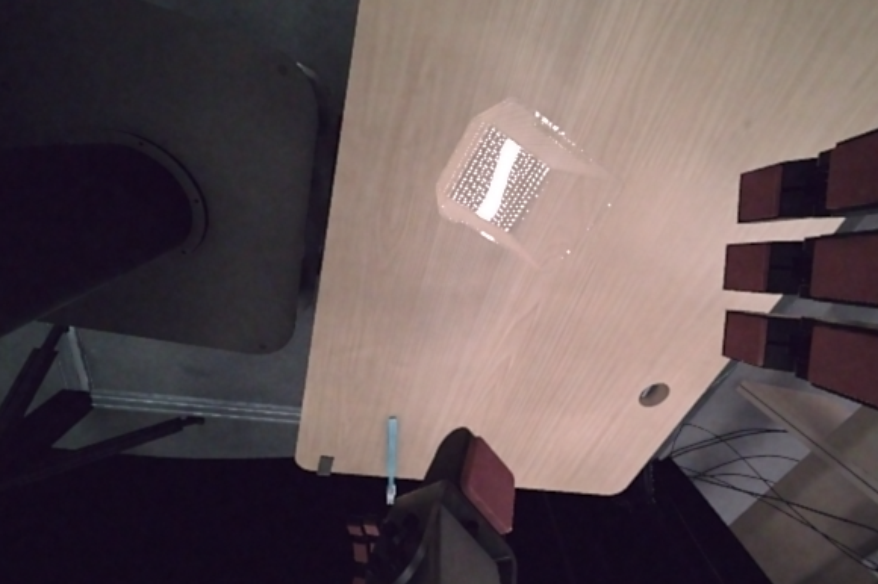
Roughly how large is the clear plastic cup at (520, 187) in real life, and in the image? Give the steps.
Actual size ≈ 12.9 cm
Edge pixels: (460, 141), (584, 236)
Size in the image = √((584 - 460)² + (236 - 141)²) = 156 px
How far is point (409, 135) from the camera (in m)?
0.305
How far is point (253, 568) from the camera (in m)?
0.996
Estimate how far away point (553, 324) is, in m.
0.423
